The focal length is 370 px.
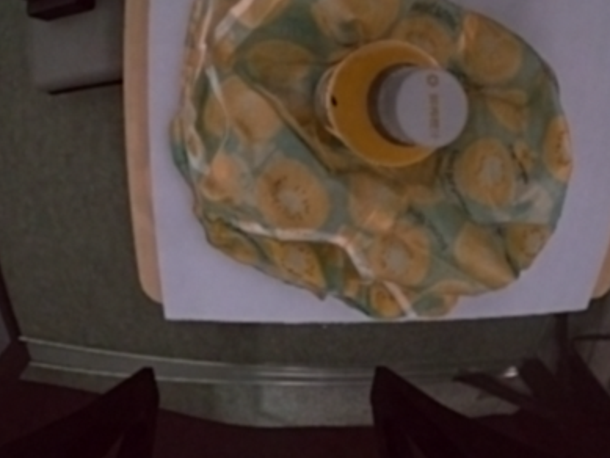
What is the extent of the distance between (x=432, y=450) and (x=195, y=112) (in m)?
0.234

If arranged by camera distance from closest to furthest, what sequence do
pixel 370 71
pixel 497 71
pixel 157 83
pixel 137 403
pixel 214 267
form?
pixel 137 403 < pixel 370 71 < pixel 497 71 < pixel 157 83 < pixel 214 267

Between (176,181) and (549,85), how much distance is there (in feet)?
0.951

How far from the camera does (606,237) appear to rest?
34.4cm

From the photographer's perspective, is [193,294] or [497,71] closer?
[497,71]

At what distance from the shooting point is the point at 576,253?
0.346m

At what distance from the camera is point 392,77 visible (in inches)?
5.11

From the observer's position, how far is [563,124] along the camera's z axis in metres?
0.210

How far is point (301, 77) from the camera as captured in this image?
0.259 m

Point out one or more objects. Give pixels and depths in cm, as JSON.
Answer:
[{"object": "orange juice bottle", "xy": [339, 91], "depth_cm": 15.3}]

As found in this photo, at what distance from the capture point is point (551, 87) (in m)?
0.208

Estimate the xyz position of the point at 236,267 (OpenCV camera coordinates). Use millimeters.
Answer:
(-59, 33, 310)

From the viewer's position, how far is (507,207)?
0.225 m

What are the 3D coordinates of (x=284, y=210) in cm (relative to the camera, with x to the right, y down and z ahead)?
(-1.2, -1.1, 22.7)

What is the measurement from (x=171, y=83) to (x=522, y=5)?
0.310 meters

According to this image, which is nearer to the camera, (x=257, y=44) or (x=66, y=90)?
(x=257, y=44)

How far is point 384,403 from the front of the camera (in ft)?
0.315

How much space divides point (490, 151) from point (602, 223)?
25.0cm
